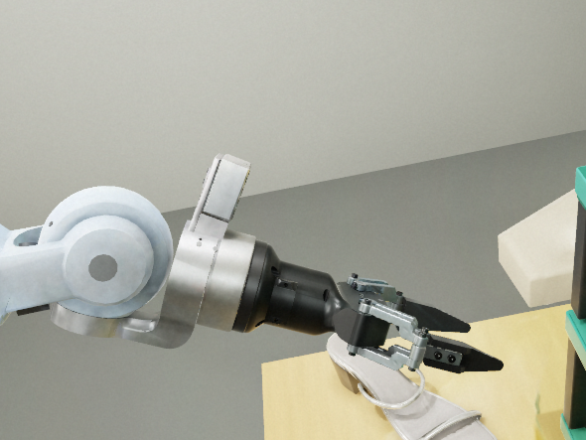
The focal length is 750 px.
How far from the camera would you say point (513,71) is (meters)? A rough figure will do.
=> 2.0 m
Straight-line distance, point (513,71) to point (28,166) (meters)? A rough figure will do.
=> 1.4 m
Can you tell if point (135,266) is closer to the camera than point (584,47)? Answer yes or no.
=> yes
